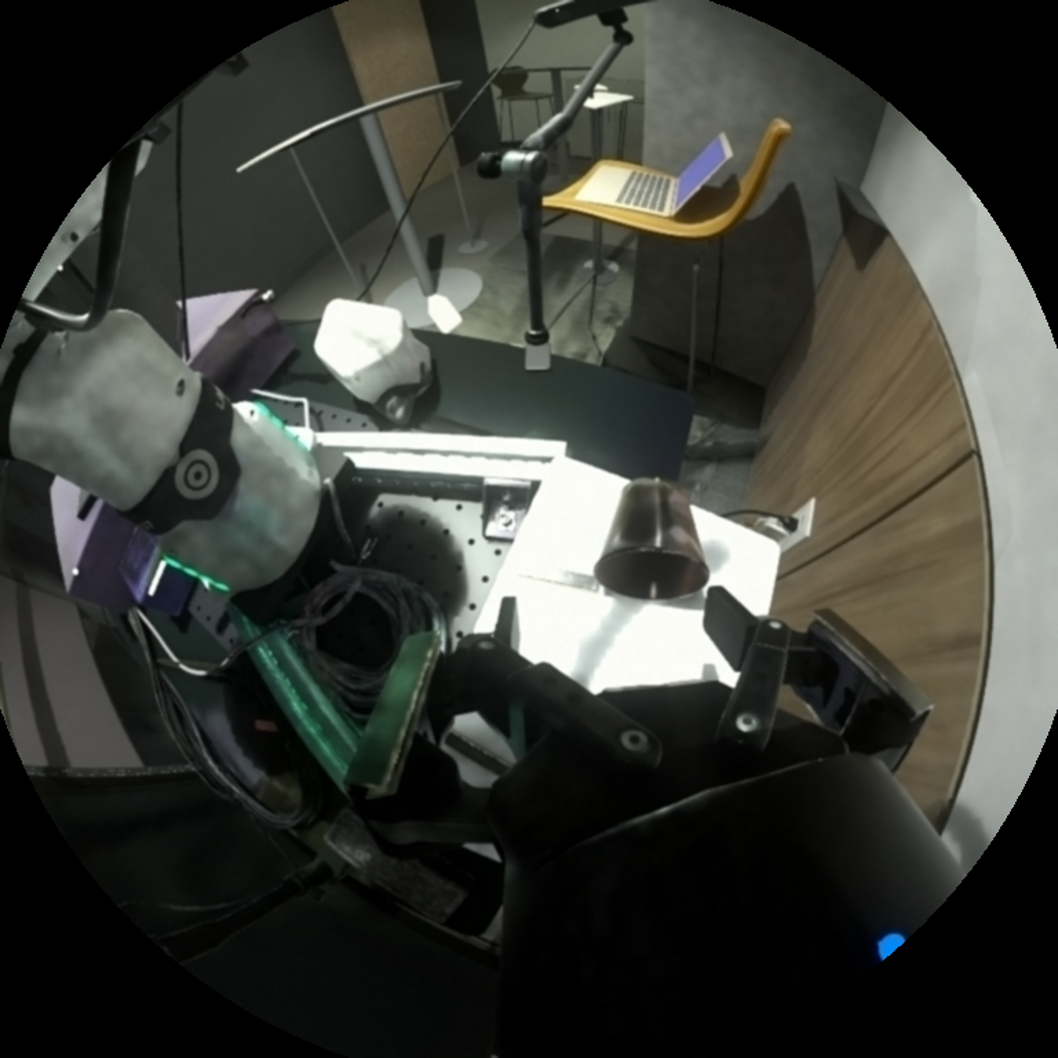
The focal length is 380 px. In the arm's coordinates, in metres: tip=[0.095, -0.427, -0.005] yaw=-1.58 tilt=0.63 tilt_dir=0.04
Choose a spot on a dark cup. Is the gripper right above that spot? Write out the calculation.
Dark cup: pixel (642, 517)
Going straight down, the gripper lands at: (593, 624)
Offset right in the image ≈ 0.028 m
Offset up in the image ≈ 0.053 m
Image right, in the arm's axes = (cos(yaw), sin(yaw)) = (cos(-1.58), sin(-1.58)) = (-0.009, -1.000)
Image up, in the arm's axes = (-sin(yaw), cos(yaw)) = (1.000, -0.009)
Move = offset right × image right + offset up × image up = 0.028 × (-0.009, -1.000) + 0.053 × (1.000, -0.009) = (0.053, -0.028) m
Target = tip + move = (0.095, -0.427) + (0.053, -0.028) = (0.148, -0.455) m
Distance to move = √(0.053² + (-0.028)²) = 0.060 m
Lined up (within 0.02 m)? 0.060 ≥ 0.02, so no
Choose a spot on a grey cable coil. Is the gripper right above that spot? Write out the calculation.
Grey cable coil: pixel (400, 586)
Going straight down, the gripper lands at: (593, 624)
Offset right in the image ≈ -0.151 m
Offset up in the image ≈ 0.037 m
Image right, in the arm's axes = (cos(yaw), sin(yaw)) = (cos(-1.58), sin(-1.58)) = (-0.009, -1.000)
Image up, in the arm's axes = (-sin(yaw), cos(yaw)) = (1.000, -0.009)
Move = offset right × image right + offset up × image up = -0.151 × (-0.009, -1.000) + 0.037 × (1.000, -0.009) = (0.038, 0.151) m
Target = tip + move = (0.095, -0.427) + (0.038, 0.151) = (0.133, -0.276) m
Distance to move = √(0.038² + 0.151²) = 0.156 m
Lined up (within 0.02 m)? 0.156 ≥ 0.02, so no
